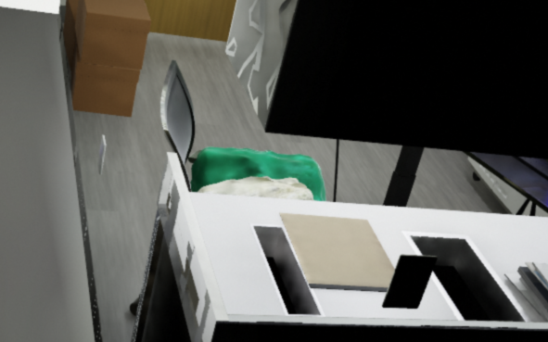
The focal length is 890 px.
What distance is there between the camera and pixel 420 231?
2209 mm

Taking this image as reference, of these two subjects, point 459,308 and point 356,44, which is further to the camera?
point 459,308

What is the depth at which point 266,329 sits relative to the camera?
1.582 meters

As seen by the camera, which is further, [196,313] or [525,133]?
[196,313]

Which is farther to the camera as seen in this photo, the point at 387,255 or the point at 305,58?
the point at 387,255

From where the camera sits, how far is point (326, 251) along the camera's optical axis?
6.629ft

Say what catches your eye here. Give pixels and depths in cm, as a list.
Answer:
- brown cardboard sheet [323, 259]: 199.0 cm

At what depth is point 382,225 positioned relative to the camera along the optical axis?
2.189 meters

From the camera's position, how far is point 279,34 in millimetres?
1346

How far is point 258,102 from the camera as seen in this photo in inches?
55.91

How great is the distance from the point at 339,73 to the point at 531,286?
0.917m

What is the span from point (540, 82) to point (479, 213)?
3.140 feet

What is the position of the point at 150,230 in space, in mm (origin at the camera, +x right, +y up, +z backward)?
(-483, -233, -3500)

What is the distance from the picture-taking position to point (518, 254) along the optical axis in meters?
2.222

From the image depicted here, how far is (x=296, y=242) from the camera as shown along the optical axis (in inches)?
79.72

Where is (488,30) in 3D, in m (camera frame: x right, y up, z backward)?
(0.329, 0.216, -1.377)

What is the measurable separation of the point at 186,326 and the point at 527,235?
0.984 meters

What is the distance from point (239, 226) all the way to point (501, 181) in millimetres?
2463
